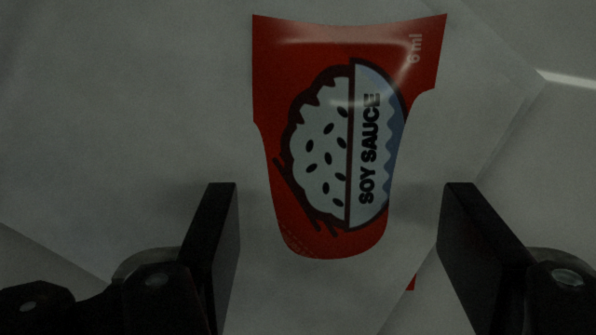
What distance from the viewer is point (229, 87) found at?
121 millimetres

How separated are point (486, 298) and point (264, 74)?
73mm

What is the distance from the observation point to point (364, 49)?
0.116 m

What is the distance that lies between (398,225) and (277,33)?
6.5 centimetres

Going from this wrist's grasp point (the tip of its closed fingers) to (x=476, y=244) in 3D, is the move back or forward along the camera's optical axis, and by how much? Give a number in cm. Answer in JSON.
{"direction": "back", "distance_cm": 2.8}

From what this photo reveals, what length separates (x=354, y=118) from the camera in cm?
12.1

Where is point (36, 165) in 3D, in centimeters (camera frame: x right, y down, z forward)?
(-7.2, -0.1, 12.8)

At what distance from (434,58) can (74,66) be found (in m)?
0.091

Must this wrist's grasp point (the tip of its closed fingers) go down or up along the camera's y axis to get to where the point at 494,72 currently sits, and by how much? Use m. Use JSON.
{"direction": "up", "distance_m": 0.036}

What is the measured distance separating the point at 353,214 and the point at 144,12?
3.01 inches

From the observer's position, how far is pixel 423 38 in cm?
11.4

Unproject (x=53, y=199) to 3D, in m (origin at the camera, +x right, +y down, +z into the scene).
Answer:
(-0.070, 0.009, 0.133)

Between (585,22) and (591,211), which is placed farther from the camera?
(591,211)

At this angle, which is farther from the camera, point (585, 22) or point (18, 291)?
point (585, 22)

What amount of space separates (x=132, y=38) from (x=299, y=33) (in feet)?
0.135

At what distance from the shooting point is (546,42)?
0.391ft

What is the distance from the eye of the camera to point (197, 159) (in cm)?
12.9

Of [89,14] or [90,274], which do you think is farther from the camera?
[90,274]

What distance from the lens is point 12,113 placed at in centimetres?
12.2

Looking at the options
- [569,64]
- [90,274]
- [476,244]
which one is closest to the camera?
[476,244]

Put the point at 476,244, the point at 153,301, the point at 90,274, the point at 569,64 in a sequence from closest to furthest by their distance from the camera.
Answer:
1. the point at 153,301
2. the point at 476,244
3. the point at 569,64
4. the point at 90,274

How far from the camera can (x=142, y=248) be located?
14.0 cm

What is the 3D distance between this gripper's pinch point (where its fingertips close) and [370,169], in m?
0.014

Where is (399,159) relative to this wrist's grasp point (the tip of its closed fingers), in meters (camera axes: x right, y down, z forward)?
(0.017, -0.013, 0.001)

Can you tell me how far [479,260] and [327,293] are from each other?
6.0cm

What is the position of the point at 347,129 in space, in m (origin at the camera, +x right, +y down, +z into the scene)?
(0.013, -0.010, 0.122)

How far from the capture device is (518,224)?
0.141 m
